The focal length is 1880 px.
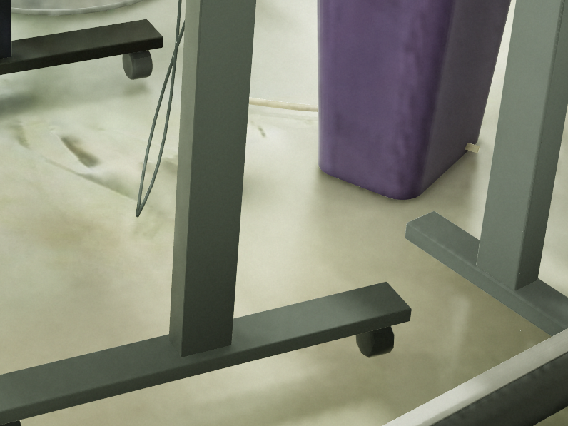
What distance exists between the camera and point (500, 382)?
93.25 inches

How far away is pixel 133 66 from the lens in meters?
3.109

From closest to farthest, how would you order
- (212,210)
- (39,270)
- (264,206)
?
(212,210)
(39,270)
(264,206)

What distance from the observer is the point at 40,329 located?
2568 millimetres

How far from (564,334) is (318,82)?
0.634 metres

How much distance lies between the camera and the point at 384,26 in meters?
2.745

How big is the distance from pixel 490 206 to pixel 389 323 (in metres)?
0.267

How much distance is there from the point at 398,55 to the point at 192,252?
0.611 meters

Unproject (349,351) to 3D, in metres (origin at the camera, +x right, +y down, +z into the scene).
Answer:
(0.089, 0.189, 2.574)

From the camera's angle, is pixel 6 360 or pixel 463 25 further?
pixel 463 25

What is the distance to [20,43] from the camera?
9.983 ft

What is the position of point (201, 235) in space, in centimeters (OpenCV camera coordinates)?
(-10.0, 2.8, 228.3)

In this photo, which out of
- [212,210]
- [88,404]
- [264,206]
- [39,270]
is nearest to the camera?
[212,210]

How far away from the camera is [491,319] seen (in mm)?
2659

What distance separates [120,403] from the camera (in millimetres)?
2448

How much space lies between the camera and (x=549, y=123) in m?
2.528

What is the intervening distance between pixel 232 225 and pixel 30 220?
0.581 m

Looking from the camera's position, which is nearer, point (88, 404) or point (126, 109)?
point (88, 404)

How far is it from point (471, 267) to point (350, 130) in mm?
311

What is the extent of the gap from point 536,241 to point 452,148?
1.190 ft

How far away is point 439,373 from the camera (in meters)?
2.547

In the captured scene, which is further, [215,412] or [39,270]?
[39,270]

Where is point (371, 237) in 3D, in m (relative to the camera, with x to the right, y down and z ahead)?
(0.130, 0.036, 2.812)
